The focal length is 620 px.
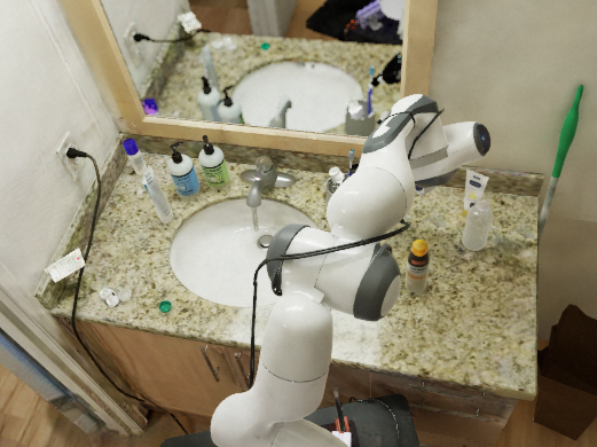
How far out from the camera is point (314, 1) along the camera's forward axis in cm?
132.8

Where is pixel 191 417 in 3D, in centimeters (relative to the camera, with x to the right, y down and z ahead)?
(-38.0, 69.3, 220.1)

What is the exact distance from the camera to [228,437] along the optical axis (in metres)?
1.031

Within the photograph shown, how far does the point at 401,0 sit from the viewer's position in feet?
4.196

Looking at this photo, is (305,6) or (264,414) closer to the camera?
(264,414)

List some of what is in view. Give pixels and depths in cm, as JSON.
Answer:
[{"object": "cabinet drawer", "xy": [423, 406], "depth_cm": 156.7}, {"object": "blue soap pump bottle", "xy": [190, 182], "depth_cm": 170.4}, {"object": "green long handled stick", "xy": [570, 132], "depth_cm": 140.5}, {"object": "green soap pump bottle", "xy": [215, 172], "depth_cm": 169.4}, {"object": "translucent plastic bottle", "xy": [480, 221], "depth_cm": 146.4}]

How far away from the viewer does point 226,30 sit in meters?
1.444

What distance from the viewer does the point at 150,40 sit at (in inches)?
59.94

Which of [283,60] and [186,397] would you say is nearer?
[283,60]

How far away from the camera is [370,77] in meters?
1.460

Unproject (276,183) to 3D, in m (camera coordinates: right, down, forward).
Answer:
(-0.061, -0.110, 1.739)

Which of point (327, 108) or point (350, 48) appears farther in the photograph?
point (327, 108)

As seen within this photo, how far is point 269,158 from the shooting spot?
1.698 meters

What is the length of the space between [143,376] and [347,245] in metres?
1.260

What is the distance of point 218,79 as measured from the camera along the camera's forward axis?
1577 mm

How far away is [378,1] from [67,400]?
1.596 meters

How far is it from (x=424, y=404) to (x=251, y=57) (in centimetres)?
97.9

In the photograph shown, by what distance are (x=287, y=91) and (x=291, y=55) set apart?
11.5cm
